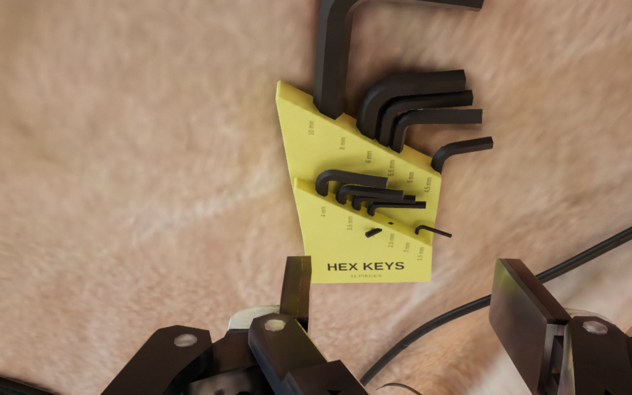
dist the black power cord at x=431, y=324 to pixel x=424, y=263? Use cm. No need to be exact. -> Around 5 centimeters, point to point.
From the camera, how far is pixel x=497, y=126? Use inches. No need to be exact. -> Estimated at 7 inches.
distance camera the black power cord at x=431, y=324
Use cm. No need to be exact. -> About 23 centimeters.
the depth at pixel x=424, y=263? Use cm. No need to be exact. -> Roughly 20 centimeters from the viewpoint.
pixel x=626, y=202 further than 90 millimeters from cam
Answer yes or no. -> yes
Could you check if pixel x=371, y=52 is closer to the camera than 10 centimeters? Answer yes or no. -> no
